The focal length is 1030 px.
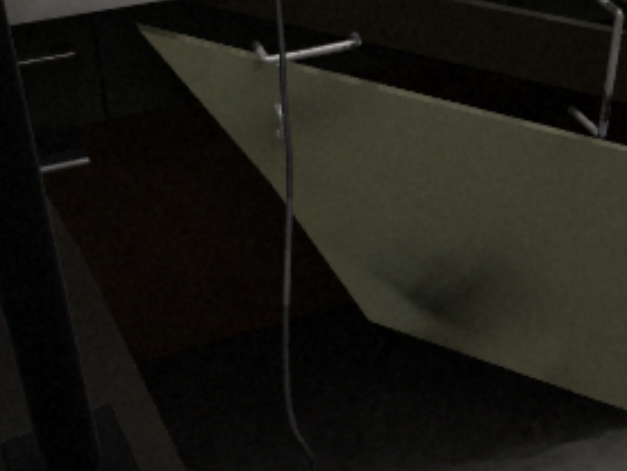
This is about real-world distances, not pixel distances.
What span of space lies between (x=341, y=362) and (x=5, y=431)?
3.852ft

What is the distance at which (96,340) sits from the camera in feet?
2.01

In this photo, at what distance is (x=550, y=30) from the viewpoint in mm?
1068

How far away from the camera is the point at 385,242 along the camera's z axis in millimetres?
1164

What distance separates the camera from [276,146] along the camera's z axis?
3.396 feet

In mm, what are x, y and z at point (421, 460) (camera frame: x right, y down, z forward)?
(162, 332, 1550)

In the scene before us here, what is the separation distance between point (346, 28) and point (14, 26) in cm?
30.0

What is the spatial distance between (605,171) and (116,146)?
0.68 meters

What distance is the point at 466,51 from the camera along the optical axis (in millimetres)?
1045

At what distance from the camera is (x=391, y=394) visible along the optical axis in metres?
1.65

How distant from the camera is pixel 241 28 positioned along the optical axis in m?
0.96

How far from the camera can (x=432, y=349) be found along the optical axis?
5.673ft

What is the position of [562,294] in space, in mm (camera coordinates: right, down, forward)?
(325, 77, 1331)

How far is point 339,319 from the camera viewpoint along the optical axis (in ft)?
5.89

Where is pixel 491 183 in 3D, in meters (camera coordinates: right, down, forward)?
(0.205, -0.060, 1.170)
